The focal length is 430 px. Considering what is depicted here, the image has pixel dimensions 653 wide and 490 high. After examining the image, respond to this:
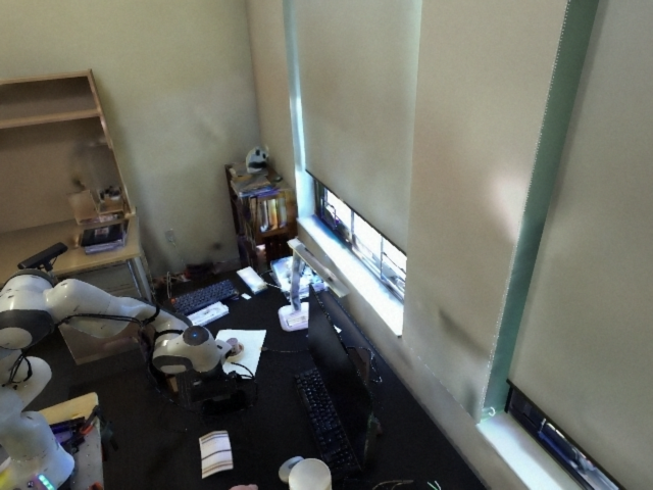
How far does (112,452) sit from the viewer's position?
7.381 ft

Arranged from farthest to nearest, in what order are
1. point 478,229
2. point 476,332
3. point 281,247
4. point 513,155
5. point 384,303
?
point 281,247 > point 384,303 > point 476,332 > point 478,229 > point 513,155

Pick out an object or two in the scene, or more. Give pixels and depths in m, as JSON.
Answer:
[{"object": "white flat box", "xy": [217, 307], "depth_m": 2.085}, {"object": "white desk lamp", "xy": [332, 282], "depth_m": 1.659}, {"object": "dark keyboard", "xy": [190, 300], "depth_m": 2.098}, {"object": "black computer monitor", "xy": [351, 413], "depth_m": 1.277}]

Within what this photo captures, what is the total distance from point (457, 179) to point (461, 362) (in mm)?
626

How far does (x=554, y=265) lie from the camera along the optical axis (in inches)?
42.10

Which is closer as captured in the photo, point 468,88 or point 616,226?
point 616,226

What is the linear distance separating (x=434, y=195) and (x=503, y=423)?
79.0 cm

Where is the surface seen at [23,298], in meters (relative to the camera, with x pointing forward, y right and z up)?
(0.972, -0.688, -0.122)

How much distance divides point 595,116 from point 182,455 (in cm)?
230.9

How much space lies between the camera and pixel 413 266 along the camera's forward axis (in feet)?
5.239

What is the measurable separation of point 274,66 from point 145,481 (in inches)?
93.36

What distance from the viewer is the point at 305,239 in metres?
2.818

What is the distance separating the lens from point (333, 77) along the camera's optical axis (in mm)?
2012

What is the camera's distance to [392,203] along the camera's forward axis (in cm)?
176.7

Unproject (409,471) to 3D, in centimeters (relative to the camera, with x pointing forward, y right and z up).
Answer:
(134.4, 26.2, -71.1)

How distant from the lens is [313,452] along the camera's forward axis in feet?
4.632

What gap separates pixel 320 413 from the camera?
1503 mm

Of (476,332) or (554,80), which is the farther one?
(476,332)
